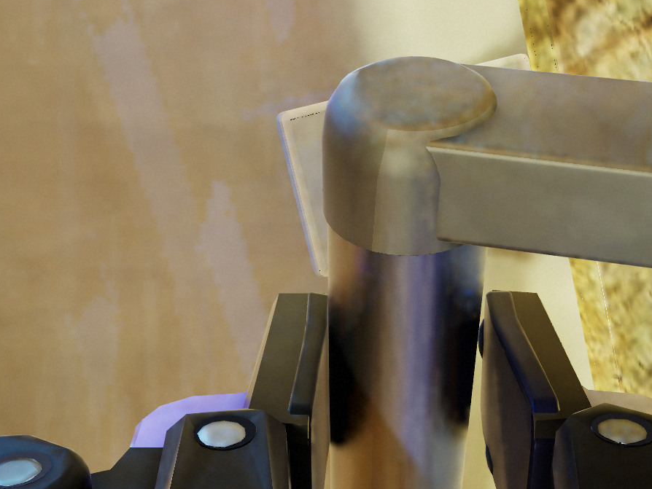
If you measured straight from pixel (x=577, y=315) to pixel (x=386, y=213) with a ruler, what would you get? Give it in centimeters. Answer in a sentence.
The actual distance between pixel (x=577, y=315) and pixel (x=386, y=213) is close to 37.0 centimeters.
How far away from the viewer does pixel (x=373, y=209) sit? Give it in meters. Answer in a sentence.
In this image, the depth of pixel (x=373, y=209) is roughly 0.106 meters.
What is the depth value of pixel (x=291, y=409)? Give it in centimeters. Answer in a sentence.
Pixel (x=291, y=409) has a depth from the camera of 10.2 centimeters.
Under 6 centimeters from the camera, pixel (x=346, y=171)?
no
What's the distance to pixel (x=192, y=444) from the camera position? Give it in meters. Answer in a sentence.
The depth of pixel (x=192, y=444) is 0.091 meters.
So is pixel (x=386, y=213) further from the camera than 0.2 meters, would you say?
no
